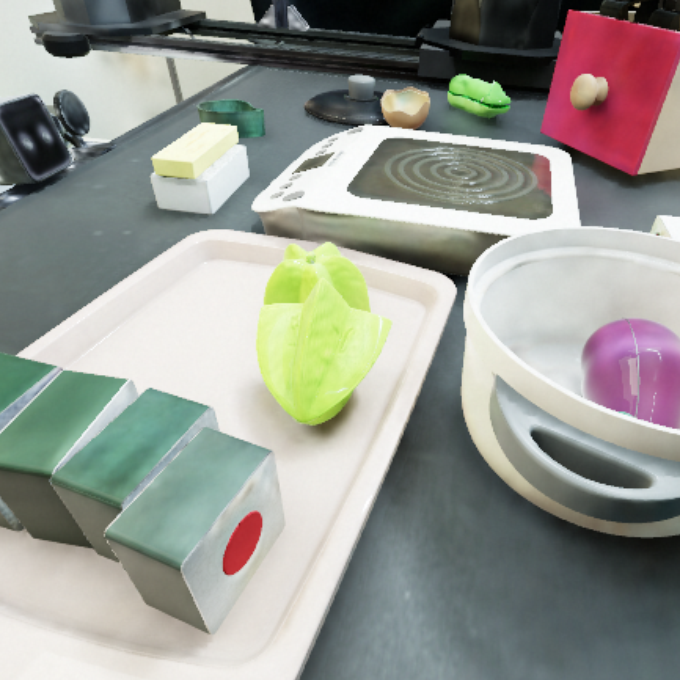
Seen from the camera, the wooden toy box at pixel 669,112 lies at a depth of fourteen inches.
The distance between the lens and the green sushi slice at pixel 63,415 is six inches.
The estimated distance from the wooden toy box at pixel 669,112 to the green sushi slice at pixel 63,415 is seventeen inches.
